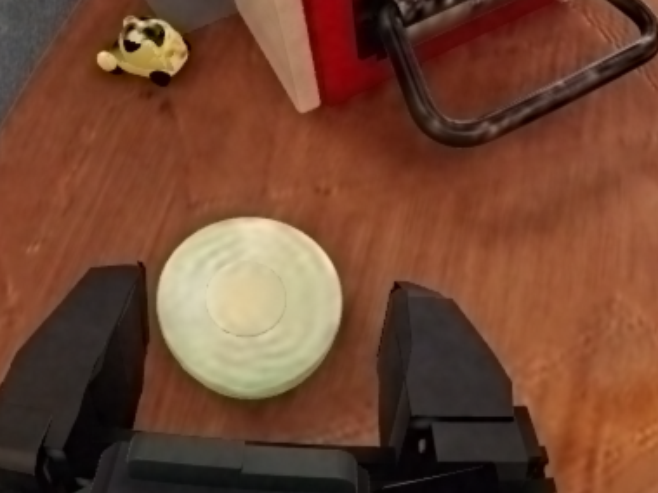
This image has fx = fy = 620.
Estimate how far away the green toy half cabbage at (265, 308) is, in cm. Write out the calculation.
Physical span ≈ 5.0 cm
Opposite edges: (156, 308), (342, 308)
Apparent span = 342 − 156 = 186 px
Depth = focal length × physical span / apparent span = 620 × 5.0 / 186 = 16.7 cm
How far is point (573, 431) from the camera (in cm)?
16.7
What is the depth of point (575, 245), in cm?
19.2
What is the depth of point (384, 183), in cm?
21.4
